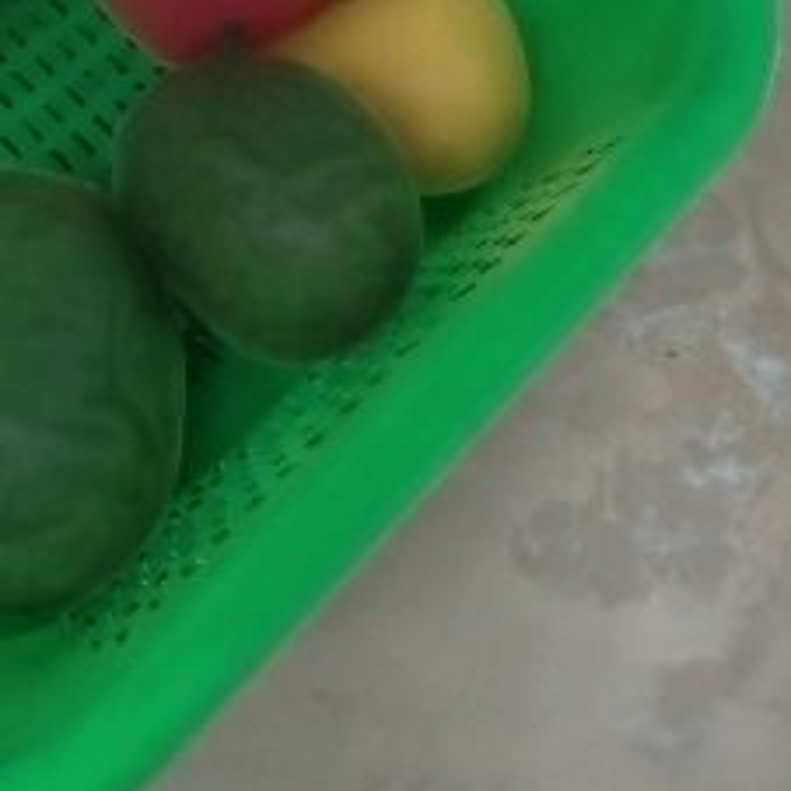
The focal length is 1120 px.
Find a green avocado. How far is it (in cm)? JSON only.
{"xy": [267, 211], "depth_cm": 19.8}
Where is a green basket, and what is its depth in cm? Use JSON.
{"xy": [684, 43], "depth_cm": 21.1}
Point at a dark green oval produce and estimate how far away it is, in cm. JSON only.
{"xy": [5, 348], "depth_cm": 18.0}
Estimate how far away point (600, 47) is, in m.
0.242
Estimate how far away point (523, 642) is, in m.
0.263
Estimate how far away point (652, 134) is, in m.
0.189
